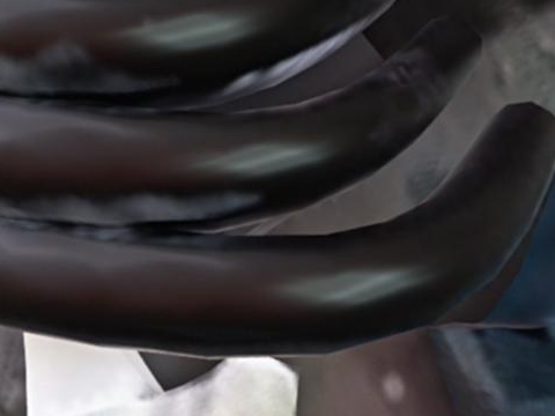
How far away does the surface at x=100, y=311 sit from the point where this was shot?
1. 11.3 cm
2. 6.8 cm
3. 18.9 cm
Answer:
2.
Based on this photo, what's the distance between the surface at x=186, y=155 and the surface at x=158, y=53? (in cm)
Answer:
1.8 cm
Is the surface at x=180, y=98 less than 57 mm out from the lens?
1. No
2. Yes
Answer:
1.
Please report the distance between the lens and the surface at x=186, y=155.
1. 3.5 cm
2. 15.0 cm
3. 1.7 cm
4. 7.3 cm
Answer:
4.
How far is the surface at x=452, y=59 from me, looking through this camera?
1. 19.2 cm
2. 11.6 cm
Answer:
2.
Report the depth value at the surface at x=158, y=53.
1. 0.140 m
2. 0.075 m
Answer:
2.
